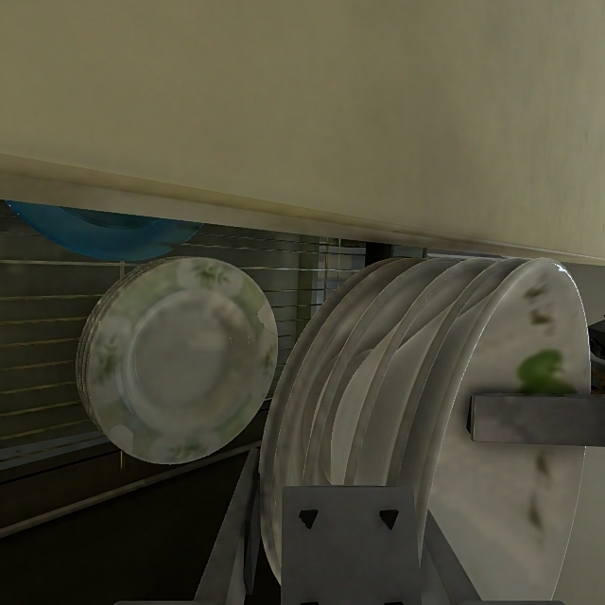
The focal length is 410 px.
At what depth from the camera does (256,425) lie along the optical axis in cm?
56.3

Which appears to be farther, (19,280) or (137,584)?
(19,280)

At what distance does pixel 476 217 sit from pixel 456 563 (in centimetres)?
15.8

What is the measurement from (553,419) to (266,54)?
0.25 metres

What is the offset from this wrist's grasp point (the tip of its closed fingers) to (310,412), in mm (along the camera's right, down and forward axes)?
(-5, -21, 37)

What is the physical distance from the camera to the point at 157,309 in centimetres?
38.9

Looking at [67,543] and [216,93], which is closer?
[216,93]

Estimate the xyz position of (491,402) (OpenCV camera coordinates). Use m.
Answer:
(0.113, 0.060, 0.248)

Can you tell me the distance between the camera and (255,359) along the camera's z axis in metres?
0.46

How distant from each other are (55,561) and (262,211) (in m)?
0.33

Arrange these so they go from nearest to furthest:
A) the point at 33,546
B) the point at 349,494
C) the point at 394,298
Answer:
the point at 349,494
the point at 394,298
the point at 33,546

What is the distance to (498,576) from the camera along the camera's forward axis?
0.745 ft

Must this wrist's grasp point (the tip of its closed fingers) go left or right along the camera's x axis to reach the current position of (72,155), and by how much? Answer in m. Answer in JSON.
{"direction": "left", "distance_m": 0.056}

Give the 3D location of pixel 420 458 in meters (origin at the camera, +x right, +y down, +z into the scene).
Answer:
(0.037, 0.050, 0.130)

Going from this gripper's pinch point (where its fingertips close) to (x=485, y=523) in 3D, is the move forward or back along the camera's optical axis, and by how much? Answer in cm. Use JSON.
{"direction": "forward", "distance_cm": 5.0}

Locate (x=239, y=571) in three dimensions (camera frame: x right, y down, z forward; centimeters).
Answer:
(-2.0, 8.6, 13.2)

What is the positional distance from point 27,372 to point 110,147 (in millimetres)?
416

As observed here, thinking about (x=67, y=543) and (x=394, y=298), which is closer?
(x=394, y=298)

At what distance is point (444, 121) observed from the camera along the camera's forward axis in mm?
184

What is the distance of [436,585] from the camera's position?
0.12 m

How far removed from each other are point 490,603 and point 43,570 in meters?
0.32

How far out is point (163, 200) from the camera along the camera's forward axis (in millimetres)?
107

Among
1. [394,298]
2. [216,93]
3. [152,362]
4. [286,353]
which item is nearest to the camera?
[216,93]

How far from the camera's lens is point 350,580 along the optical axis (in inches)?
3.14

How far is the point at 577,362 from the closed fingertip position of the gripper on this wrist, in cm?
16.9

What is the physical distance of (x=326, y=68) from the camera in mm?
132

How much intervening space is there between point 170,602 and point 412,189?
160mm
